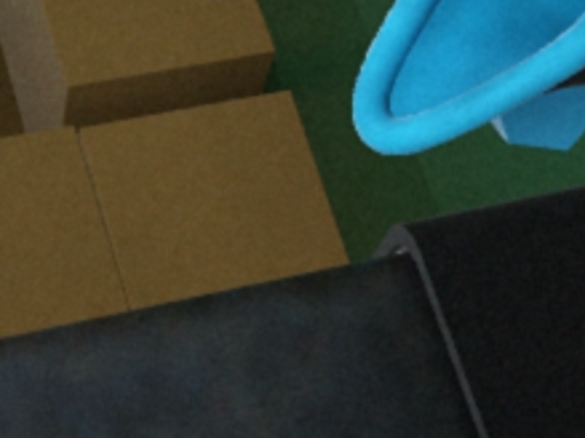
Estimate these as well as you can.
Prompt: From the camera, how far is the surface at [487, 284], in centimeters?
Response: It's roughly 58 cm from the lens.

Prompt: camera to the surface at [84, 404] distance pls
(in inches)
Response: Its depth is about 21 in.

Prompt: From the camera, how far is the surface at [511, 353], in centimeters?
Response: Somewhere near 57 cm.

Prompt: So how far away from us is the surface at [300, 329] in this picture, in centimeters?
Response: Estimated at 56 cm.

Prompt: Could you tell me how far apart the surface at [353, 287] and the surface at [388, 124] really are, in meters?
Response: Approximately 0.25 m.

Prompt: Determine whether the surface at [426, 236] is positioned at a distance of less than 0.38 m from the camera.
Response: no

